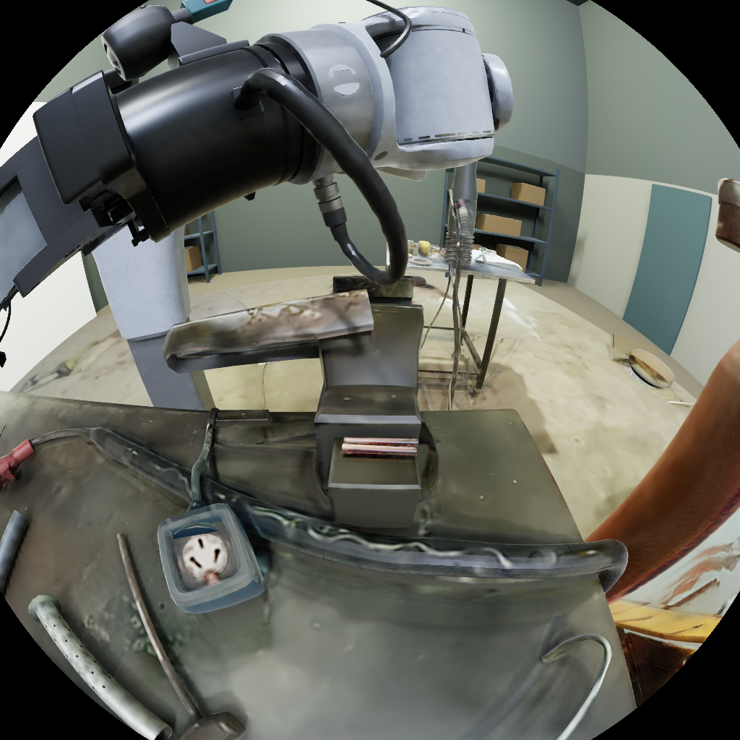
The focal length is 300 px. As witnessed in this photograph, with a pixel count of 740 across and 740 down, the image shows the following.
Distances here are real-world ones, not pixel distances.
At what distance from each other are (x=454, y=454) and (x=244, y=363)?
9.11 inches

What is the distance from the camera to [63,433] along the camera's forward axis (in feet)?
0.803

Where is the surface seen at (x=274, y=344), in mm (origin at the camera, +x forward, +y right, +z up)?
(268, -89, 24)

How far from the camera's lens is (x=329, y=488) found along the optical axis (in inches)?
6.79

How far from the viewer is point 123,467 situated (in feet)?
0.801

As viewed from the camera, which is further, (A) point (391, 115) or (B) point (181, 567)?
(B) point (181, 567)

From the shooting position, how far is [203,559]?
140mm

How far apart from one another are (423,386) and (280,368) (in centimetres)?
95.9

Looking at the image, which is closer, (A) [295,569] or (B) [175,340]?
(A) [295,569]

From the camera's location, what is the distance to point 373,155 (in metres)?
0.104

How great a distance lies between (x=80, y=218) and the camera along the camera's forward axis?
43 mm

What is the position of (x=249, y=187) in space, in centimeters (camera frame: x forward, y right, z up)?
(9.2, -4.6, 7.0)

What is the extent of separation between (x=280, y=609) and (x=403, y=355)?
0.219m

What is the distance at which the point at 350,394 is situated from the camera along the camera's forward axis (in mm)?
218

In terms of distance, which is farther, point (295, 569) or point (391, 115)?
point (295, 569)

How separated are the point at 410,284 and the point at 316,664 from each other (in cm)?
37.7

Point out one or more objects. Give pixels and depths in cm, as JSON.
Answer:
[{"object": "electrical plug cable", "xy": [194, 478], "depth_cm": 20.5}, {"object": "long slab", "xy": [305, 316], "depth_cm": 22.9}, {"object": "dark grey metal block", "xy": [366, 496], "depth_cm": 17.6}, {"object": "hammer", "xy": [126, 560], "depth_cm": 15.5}, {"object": "blue-grey electrical plug", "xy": [213, 537], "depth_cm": 15.4}]

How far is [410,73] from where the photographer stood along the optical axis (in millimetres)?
90
